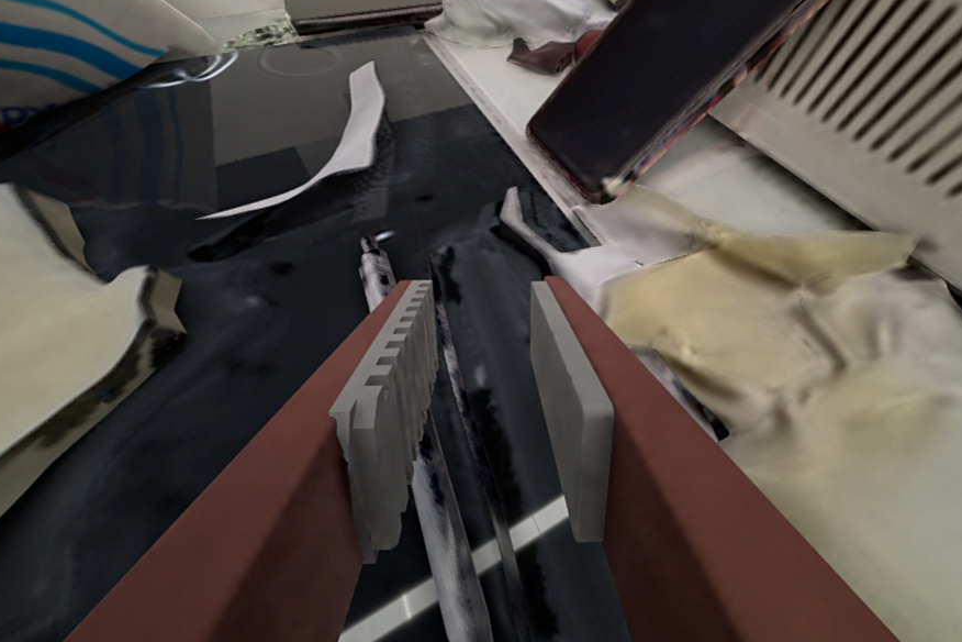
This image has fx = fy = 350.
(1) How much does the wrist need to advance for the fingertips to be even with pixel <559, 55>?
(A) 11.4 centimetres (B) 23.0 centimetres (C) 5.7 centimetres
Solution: (B)
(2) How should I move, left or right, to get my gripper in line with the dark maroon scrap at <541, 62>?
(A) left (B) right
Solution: (B)
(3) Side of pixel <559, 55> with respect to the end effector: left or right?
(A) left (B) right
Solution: (B)
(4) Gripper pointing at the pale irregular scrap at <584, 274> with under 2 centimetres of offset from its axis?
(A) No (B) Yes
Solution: (A)
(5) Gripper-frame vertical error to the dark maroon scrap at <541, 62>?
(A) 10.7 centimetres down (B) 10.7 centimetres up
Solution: (B)
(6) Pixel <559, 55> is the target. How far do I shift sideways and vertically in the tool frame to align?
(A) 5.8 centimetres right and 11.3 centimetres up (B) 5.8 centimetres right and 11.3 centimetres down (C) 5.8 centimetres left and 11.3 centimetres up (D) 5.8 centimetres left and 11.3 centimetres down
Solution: (A)
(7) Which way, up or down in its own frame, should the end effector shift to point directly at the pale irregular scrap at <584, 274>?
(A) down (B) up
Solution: (A)
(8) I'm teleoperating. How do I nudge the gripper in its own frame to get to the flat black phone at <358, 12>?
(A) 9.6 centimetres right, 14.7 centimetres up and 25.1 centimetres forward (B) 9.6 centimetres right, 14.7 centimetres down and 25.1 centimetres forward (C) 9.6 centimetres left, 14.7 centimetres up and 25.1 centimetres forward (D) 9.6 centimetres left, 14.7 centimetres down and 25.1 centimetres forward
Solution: (C)
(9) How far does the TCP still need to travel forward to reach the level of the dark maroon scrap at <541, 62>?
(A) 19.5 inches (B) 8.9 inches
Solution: (B)
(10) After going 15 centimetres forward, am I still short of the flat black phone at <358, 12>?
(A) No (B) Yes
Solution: (B)
